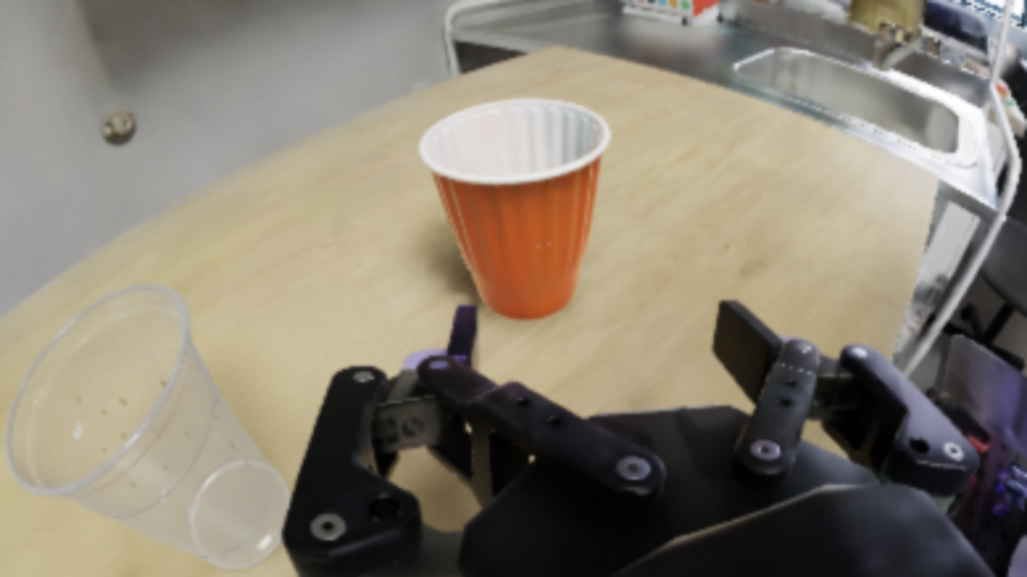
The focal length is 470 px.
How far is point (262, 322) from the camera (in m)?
0.309
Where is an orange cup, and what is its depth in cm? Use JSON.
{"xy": [496, 193], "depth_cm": 21.0}
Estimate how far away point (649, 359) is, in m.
0.252
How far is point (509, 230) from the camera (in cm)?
22.6
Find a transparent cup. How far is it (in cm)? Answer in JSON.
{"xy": [114, 362], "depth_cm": 16.3}
